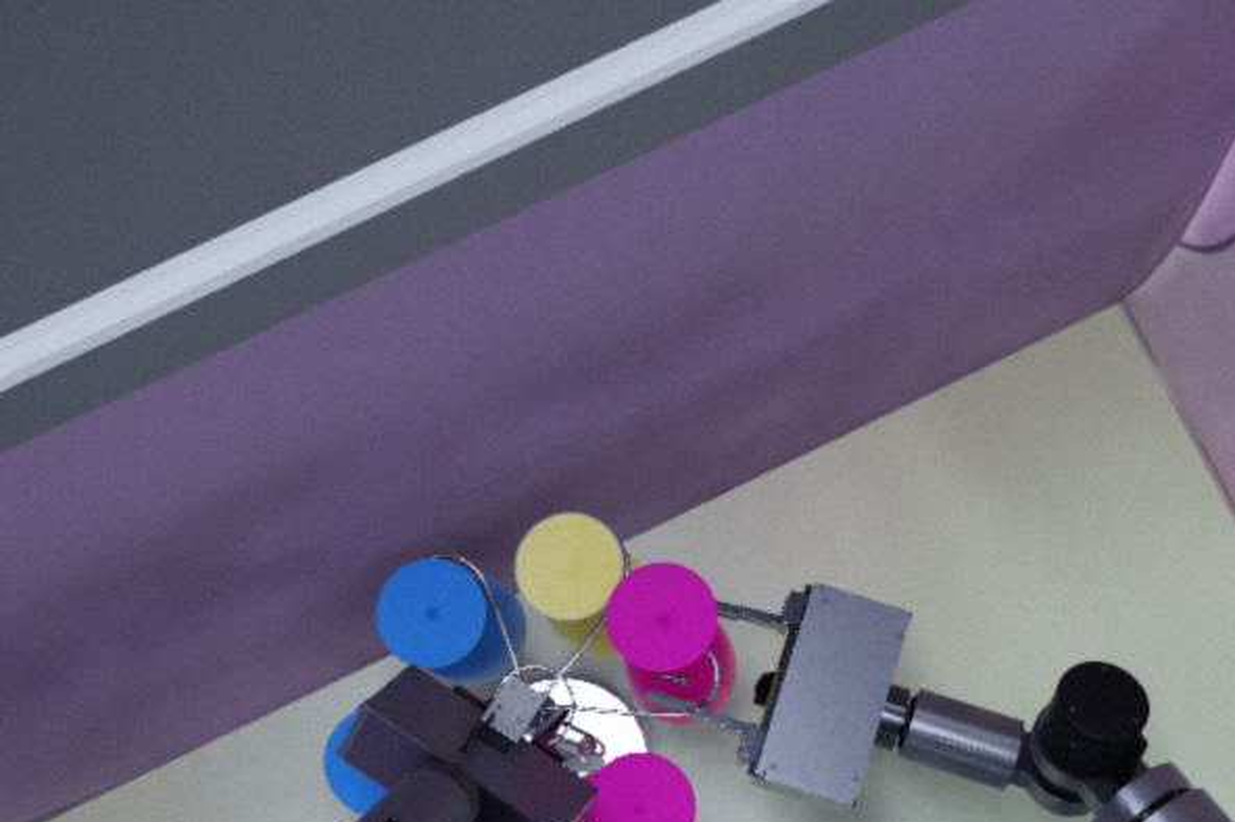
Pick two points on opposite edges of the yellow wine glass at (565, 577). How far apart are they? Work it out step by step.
Real size ≈ 7.4 cm
Edges: (534, 609), (611, 532)
Apparent size = √((611 - 534)² + (609 - 532)²) = 109 px
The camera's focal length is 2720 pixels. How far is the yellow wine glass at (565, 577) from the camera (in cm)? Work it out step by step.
Distance = focal length × real size / apparent size = 2720 × 7.4 / 109 = 184.7 cm
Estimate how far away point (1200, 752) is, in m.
2.185
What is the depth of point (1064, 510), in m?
2.221
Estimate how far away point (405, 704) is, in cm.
169.8
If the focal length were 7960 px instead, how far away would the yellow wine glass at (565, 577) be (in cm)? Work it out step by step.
Distance = focal length × real size / apparent size = 7960 × 7.4 / 109 = 540.4 cm
